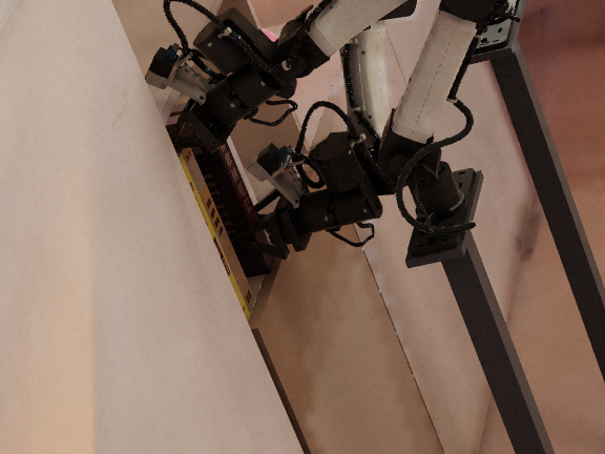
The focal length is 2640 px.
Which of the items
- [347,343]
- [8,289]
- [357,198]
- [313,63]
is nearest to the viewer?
[8,289]

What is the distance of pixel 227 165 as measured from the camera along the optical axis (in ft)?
12.30

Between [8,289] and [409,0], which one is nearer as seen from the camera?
[8,289]

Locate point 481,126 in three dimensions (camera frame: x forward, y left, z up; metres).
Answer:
(5.051, -0.342, 0.192)

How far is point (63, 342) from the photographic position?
10.172 ft

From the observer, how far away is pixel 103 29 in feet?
11.17

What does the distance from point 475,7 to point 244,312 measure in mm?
594

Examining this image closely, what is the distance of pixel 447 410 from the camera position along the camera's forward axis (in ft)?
14.65

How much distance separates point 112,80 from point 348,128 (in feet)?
1.61

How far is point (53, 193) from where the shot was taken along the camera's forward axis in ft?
10.36

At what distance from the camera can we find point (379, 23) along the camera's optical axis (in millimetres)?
3761

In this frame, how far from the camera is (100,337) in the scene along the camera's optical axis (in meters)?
3.20

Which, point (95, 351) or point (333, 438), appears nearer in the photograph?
point (95, 351)

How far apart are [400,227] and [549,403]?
0.49 meters

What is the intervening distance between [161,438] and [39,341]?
32.8 centimetres

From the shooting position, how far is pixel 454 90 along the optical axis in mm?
3510

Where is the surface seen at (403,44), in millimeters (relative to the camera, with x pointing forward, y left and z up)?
(4675, -179, 323)

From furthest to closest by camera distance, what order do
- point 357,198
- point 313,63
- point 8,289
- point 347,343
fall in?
point 347,343 → point 357,198 → point 313,63 → point 8,289

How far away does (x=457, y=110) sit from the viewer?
491.4cm

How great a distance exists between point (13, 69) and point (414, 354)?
1396mm

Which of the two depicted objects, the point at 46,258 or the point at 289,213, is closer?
the point at 46,258

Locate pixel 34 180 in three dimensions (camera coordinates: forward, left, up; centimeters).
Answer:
(311.5, 31.7, 5.5)

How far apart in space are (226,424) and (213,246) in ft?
0.83
